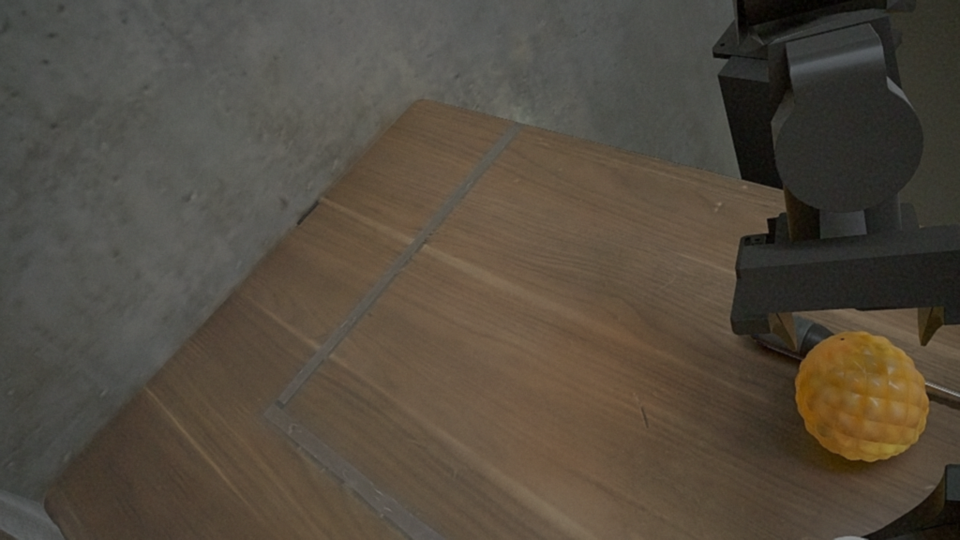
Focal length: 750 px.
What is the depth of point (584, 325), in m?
0.757
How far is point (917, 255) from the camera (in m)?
0.323
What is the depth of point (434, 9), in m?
1.113
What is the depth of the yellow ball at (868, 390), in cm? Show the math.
True size ≈ 8.7 cm
Endpoints: (819, 440), (905, 353)
Size in pixels = √((905 - 819)² + (440 - 353)²) = 122 px
Depth = focal length × true size / size in pixels = 750 × 8.7 / 122 = 53.5 cm
